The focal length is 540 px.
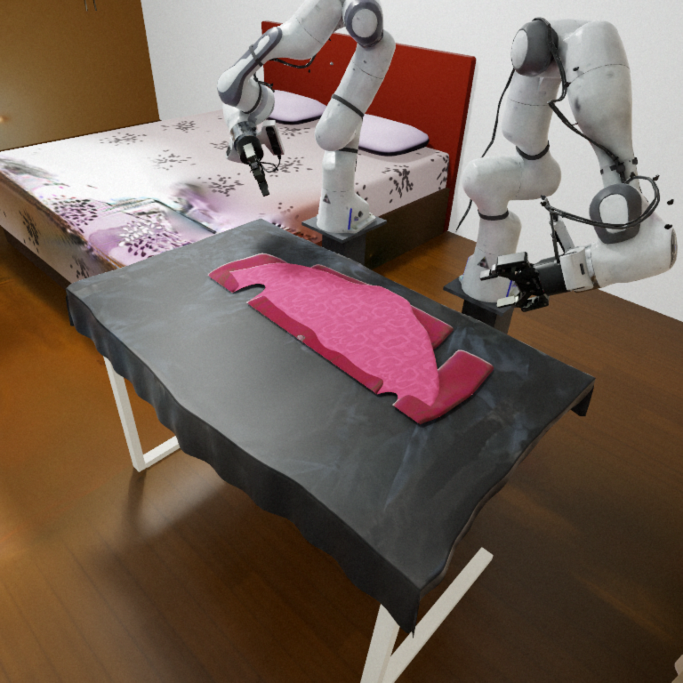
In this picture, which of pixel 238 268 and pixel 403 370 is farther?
pixel 238 268

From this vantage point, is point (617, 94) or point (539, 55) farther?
point (539, 55)

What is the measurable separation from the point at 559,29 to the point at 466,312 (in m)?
0.794

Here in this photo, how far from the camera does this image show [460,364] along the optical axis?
4.268 ft

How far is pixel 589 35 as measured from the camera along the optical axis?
0.998 m

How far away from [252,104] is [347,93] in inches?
11.14

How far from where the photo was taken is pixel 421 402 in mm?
1186

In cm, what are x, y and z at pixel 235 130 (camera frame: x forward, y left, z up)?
(163.3, 32.1, 63.8)

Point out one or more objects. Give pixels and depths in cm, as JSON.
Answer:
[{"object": "pink garment", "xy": [359, 328], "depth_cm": 139.6}]

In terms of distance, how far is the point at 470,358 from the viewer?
4.328 ft

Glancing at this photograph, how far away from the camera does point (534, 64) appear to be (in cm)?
108.7

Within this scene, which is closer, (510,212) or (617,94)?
(617,94)

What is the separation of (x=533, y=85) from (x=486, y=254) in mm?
431

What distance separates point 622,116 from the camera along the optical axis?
1.005m

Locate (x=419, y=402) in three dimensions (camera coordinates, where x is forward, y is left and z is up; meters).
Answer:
(1.185, -0.171, -0.134)

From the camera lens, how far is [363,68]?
1548mm

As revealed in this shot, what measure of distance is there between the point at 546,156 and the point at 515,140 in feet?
0.315

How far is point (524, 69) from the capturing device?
1112 mm
